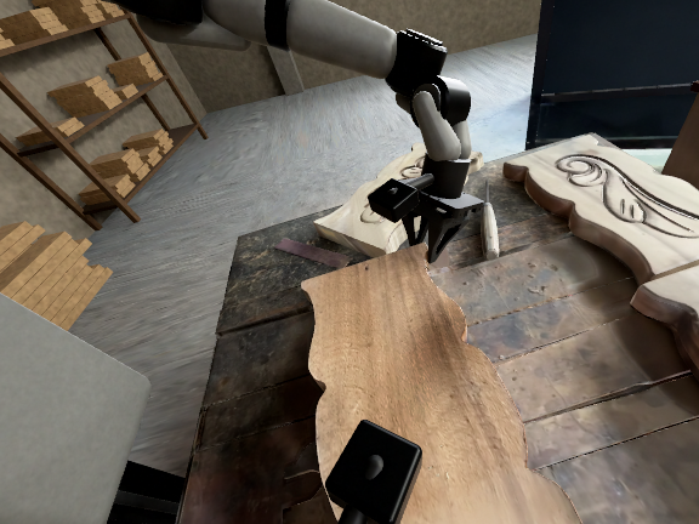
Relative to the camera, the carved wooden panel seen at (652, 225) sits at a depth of 378 mm.
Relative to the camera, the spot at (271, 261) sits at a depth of 620 mm.
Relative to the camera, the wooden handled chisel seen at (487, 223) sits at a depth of 480 mm.
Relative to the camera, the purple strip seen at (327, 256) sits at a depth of 576 mm.
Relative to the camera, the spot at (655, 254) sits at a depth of 345 mm.
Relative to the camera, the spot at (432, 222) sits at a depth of 379 mm.
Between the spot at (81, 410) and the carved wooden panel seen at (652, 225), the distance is 698 mm.
